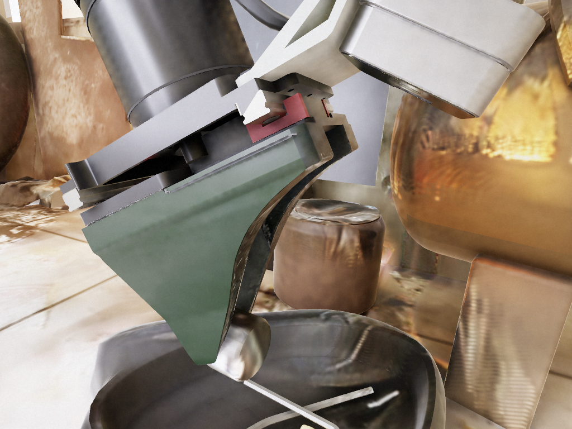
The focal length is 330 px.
the surface at (103, 26) distance from lens: 114mm.
sensor-to-surface at (82, 51) distance: 629mm.
the surface at (169, 52) camera depth: 110mm.
camera depth of the surface at (461, 62): 76mm.
point-to-point distance the surface at (461, 62)–the surface at (169, 52): 89mm.
farther object (the surface at (314, 215) | the surface at (395, 49)): The surface at (314, 215).
